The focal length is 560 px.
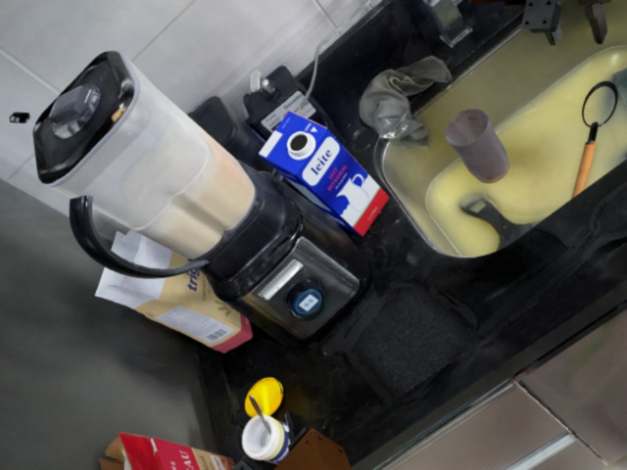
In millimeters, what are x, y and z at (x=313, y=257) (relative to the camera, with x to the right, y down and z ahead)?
(-1, 28, 707)

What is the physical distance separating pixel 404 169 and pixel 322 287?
32.3 centimetres

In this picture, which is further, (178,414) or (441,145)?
(441,145)

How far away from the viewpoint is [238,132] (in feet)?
2.847

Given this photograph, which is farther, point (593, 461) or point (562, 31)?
point (593, 461)

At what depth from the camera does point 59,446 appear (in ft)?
2.022

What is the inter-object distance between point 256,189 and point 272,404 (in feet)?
0.919

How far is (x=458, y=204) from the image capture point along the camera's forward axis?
37.81 inches

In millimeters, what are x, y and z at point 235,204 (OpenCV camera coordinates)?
(-88, -35, 641)

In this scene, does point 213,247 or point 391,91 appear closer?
point 213,247

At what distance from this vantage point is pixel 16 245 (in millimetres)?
776

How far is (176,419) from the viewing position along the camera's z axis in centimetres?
81.2

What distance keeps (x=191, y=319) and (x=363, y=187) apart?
30.7 cm

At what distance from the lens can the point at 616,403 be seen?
2.838ft

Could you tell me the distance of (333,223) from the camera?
2.724ft

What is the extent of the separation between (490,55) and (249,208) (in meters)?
0.502

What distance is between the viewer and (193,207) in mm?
624

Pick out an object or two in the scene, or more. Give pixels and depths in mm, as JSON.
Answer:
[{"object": "chrome tap", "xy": [451, 15], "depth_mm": 885}, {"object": "black kitchen utensil", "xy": [482, 210], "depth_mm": 923}, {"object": "pink drinking glass", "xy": [473, 150], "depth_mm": 867}, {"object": "grey dishcloth", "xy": [385, 103], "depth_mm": 904}, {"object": "clear blender jar", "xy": [169, 154], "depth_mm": 563}]
